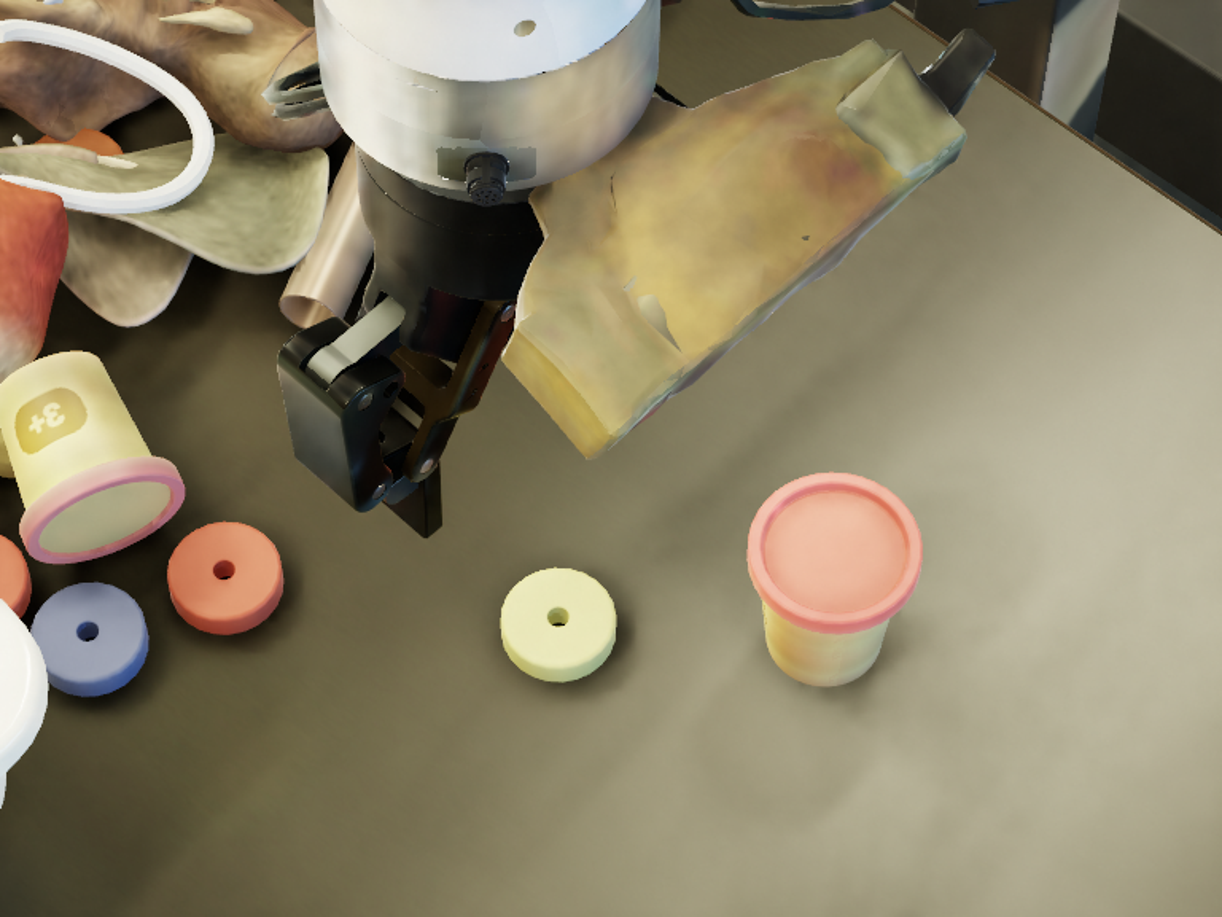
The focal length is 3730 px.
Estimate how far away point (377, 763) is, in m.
1.184
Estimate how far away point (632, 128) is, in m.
0.955
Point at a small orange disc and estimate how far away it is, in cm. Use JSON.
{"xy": [194, 585], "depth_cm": 120.4}
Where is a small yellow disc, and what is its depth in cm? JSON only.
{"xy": [562, 596], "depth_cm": 120.1}
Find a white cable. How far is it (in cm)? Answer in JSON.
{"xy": [204, 129], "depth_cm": 127.1}
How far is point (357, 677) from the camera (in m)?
1.199
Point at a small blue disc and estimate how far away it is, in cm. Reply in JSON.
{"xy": [61, 651], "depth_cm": 119.1}
